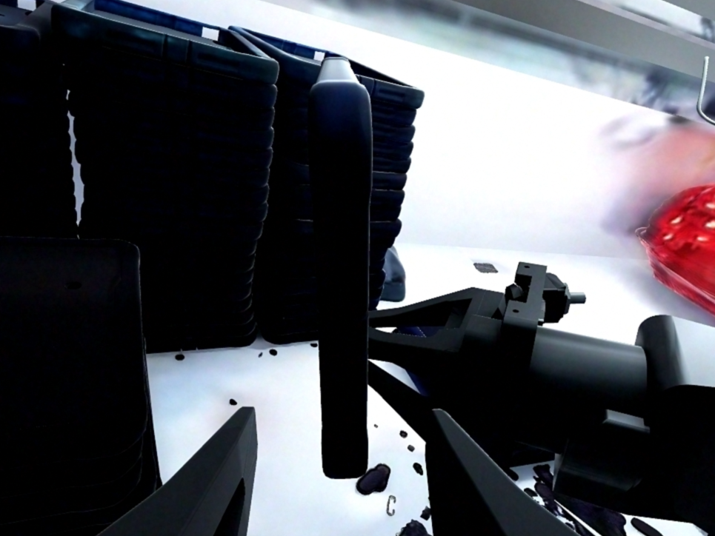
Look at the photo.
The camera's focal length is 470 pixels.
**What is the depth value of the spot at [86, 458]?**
8.7 inches from the camera.

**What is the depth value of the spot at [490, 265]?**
35.1 inches from the camera.

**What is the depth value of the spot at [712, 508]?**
7.5 inches from the camera.

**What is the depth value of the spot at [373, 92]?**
16.7 inches from the camera.

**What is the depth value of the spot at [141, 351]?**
10.8 inches from the camera.

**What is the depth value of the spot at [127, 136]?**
13.5 inches from the camera.

